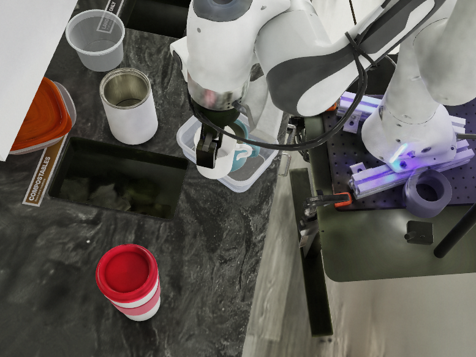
Q: will need to grip the round clear plastic tub at (102,35), how wide is it
(in cm)
A: 10.8 centimeters
Q: How far does the camera sit from the round clear plastic tub at (102,35)? (in cm)
A: 122.6 centimeters
Q: What's the range from the camera to the cup at (136,310)? (in cm)
A: 88.1 centimeters
